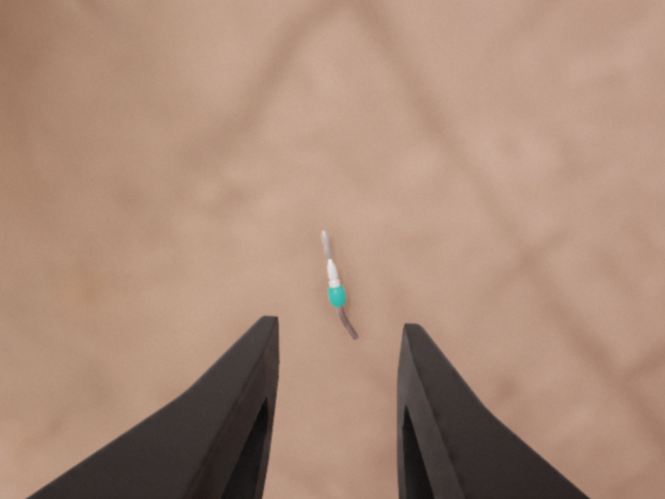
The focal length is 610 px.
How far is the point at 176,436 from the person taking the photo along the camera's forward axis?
0.067m

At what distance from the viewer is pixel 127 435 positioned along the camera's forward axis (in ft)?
0.220

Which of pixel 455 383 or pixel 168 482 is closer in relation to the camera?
pixel 168 482

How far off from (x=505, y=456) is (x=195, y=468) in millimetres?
33

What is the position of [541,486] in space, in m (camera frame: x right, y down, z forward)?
(0.021, 0.024, 0.061)

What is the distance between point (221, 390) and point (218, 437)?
1.1 centimetres

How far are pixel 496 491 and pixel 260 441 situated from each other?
0.049 m

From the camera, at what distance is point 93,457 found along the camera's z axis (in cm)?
6.3

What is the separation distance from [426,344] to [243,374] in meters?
0.031

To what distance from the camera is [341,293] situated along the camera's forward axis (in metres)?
0.153

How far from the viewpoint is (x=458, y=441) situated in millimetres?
69

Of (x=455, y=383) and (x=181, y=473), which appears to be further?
(x=455, y=383)

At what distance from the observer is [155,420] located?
7.1 cm

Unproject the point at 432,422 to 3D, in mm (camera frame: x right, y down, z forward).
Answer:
(13, 22, 76)

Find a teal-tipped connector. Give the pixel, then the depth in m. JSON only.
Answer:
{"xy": [334, 293], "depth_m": 0.152}

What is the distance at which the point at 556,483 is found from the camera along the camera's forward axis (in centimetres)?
6.2

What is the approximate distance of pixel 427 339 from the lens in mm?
101

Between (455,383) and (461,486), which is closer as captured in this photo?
(461,486)
